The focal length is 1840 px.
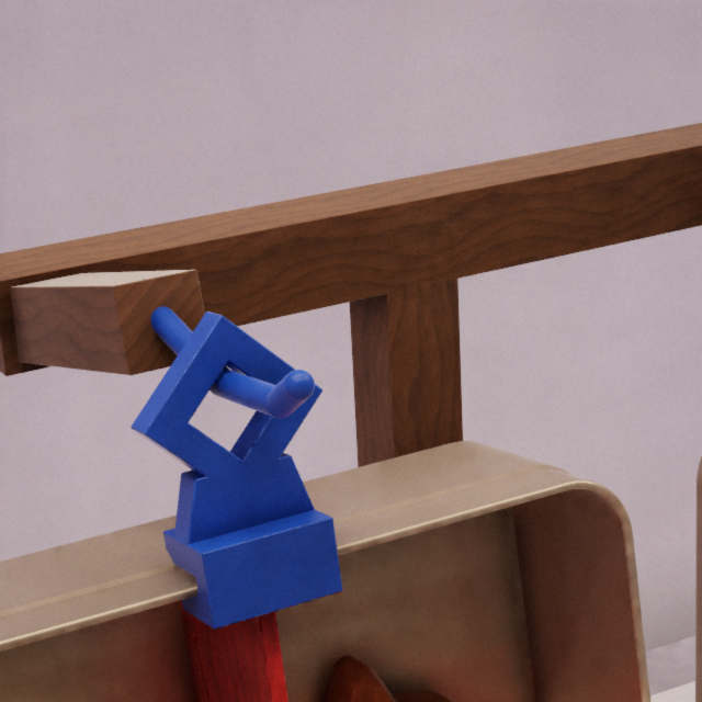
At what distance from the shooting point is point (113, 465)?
80.1 centimetres

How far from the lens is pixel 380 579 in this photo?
459mm

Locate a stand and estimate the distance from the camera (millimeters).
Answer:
(415,359), 540 millimeters

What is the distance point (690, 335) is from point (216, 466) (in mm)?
590

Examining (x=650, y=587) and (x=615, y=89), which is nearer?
(x=615, y=89)

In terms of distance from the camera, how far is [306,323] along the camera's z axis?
82.1 centimetres

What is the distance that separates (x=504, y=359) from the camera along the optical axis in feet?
2.89

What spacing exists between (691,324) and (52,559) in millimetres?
577

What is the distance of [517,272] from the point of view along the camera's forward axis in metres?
0.87

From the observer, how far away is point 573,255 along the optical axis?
88.0 centimetres

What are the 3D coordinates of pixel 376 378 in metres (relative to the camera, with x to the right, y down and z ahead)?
(0.008, 0.008, 0.546)

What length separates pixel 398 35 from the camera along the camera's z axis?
78.7cm

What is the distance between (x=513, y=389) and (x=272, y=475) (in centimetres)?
51.4

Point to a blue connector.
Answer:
[227,501]

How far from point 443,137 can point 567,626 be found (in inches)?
15.46

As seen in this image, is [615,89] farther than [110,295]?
Yes

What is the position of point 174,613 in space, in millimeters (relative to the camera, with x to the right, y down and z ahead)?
(-42, 62, 435)

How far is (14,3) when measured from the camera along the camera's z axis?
69.8 cm

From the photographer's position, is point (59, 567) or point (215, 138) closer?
point (59, 567)
